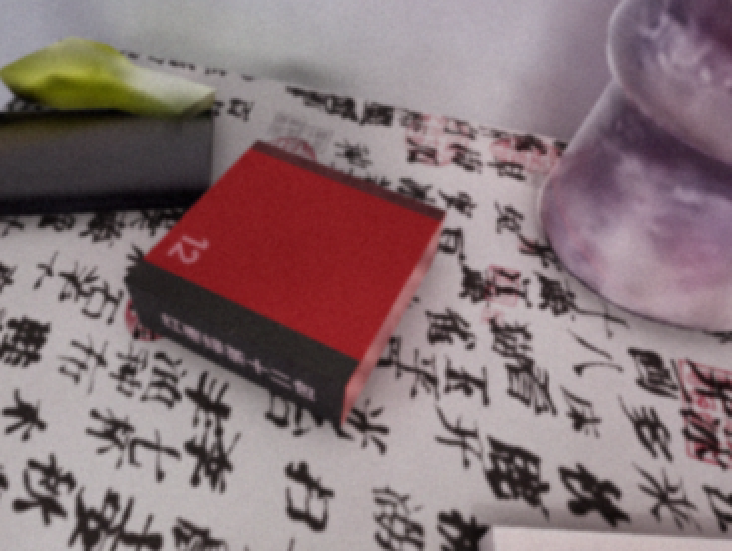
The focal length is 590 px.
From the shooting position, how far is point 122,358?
24.2 cm

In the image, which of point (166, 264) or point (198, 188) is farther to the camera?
point (198, 188)

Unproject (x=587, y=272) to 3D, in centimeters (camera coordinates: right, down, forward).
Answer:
(10.1, -0.2, 27.6)

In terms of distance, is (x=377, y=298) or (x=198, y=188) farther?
(x=198, y=188)

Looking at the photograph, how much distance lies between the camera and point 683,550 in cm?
19.5

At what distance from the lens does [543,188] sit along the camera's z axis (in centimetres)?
31.0

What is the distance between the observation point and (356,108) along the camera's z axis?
361 mm

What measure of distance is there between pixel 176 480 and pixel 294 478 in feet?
0.142

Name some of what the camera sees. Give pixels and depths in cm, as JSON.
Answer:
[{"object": "yellow-green wrapper", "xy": [174, 100], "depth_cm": 31.9}]

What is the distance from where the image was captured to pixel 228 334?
0.712ft

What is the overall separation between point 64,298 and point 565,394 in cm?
22.2

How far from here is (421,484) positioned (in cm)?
22.1

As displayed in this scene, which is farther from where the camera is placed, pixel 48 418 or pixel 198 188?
pixel 198 188

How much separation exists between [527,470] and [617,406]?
0.051 m

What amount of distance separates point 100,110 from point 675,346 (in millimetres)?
319

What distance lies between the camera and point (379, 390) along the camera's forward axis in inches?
9.57

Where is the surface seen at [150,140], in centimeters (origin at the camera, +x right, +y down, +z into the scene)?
(-11.8, -7.3, 31.3)

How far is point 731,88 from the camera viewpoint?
7.52 inches
